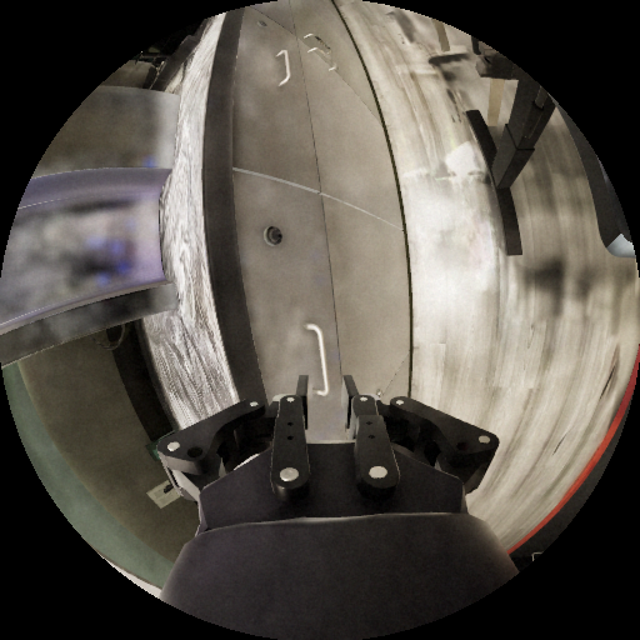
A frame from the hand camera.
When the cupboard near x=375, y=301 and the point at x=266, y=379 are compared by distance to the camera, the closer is the point at x=266, y=379.
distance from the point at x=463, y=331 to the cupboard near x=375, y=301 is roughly twenty inches
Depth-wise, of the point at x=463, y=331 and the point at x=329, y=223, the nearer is the point at x=329, y=223.
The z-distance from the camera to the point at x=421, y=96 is twenty-one inches.
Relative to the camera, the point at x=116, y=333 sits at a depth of nineteen inches.
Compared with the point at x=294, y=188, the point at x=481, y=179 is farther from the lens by eleven inches.
